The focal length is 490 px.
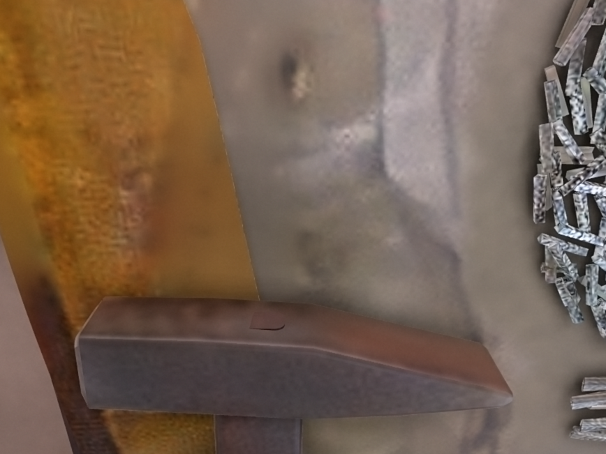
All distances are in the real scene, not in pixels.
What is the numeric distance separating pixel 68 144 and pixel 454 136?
0.236ft

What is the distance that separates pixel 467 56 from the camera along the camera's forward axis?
3.52 inches

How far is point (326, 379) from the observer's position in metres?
0.08

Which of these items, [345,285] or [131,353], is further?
[345,285]

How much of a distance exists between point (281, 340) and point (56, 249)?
53 mm

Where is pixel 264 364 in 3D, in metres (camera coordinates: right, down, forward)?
(-0.006, 0.022, 0.078)

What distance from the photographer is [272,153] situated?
3.70 inches

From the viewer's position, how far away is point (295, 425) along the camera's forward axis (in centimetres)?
8.7

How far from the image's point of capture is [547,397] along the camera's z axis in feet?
0.38

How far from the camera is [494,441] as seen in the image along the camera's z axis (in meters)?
0.12

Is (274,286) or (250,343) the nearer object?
(250,343)

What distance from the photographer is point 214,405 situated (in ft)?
0.27

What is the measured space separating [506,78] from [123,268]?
0.08m

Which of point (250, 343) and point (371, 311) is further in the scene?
point (371, 311)

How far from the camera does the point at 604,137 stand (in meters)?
0.09

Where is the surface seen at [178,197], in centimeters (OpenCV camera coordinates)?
(-2.4, -0.6, 9.6)

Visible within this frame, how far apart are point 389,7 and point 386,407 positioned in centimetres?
6.8
